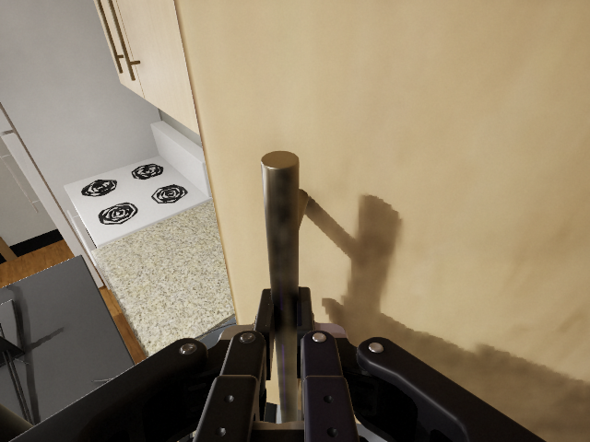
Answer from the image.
Question: Camera-wise, the spot at (314,224) or the spot at (434,62), which is closer?
Answer: the spot at (434,62)

Question: Are the camera and the spot at (448,66) separated by more than 200 mm? Write 1 for yes and 0 for no.
Answer: 0

Question: Depth to the spot at (60,57), please. Report lengths in millimetres.
Answer: about 1440 mm

Question: Can you tell me which is farther away, the spot at (60,189) or the spot at (44,40)?
Answer: the spot at (60,189)

